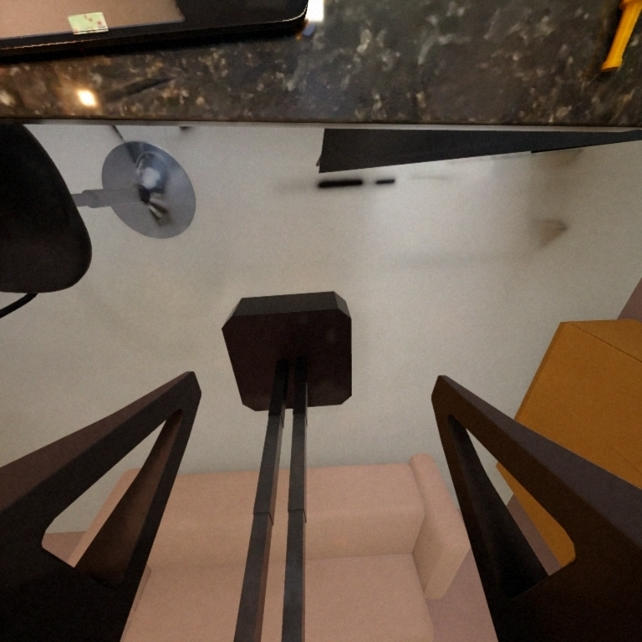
lateral correction for the yellow handled screwdriver at (634, 10): Right
the yellow handled screwdriver at (634, 10) along-axis offset from the fingertips: 8.9 inches
the spot at (350, 70) separation from fingertips: 10.4 inches
the spot at (94, 32) distance from fingertips: 11.8 inches
remaining fingertip advance to the spot at (248, 42): 8.7 inches
